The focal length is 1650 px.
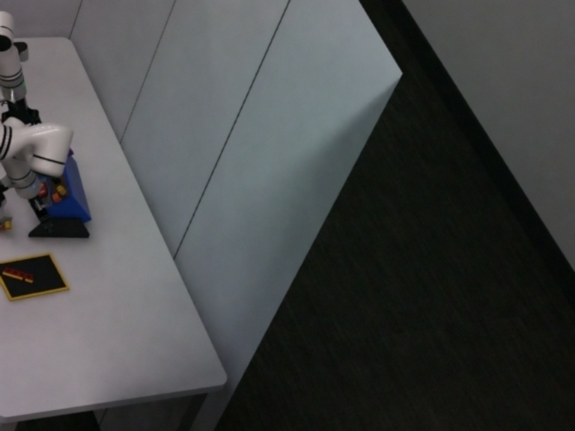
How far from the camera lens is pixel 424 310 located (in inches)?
210.79

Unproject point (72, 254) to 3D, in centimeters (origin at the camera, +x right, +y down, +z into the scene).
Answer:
(-51.9, 9.5, 397.9)

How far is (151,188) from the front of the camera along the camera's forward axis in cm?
419.1

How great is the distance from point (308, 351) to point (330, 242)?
0.494 m

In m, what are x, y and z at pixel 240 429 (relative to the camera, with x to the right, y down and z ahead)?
(-0.135, 0.617, 4.760)

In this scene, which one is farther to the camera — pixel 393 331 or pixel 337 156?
pixel 393 331

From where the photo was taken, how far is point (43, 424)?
4.534m

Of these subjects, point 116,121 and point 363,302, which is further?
point 363,302

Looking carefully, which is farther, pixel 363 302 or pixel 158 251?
pixel 363 302

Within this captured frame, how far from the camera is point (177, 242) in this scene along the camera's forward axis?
4091 millimetres

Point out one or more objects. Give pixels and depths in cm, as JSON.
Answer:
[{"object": "mat", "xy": [44, 282], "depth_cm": 388.2}]

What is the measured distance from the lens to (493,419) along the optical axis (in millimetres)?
5131

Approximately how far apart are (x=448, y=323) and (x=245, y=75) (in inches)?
73.33

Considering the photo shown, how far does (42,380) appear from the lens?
369.2cm

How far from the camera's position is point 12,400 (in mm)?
3626

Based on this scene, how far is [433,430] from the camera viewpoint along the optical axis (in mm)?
5012

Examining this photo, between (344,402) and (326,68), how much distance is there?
1.769m

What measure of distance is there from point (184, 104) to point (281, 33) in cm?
50.0
